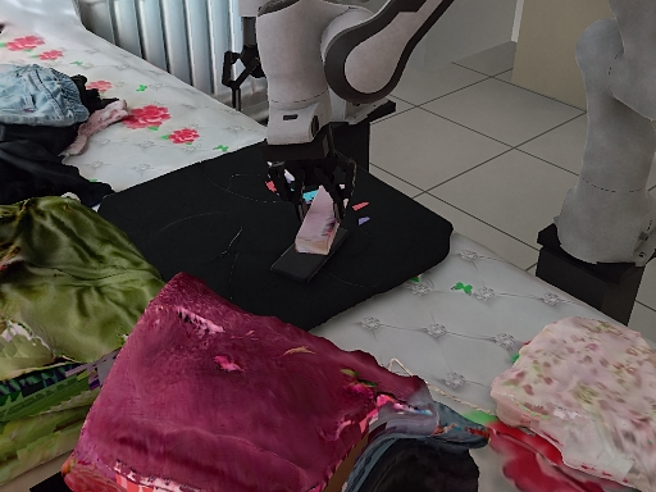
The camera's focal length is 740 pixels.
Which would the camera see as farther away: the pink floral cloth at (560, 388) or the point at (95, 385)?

the pink floral cloth at (560, 388)

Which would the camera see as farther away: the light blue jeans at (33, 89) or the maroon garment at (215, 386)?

the light blue jeans

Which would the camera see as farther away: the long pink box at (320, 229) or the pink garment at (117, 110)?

the pink garment

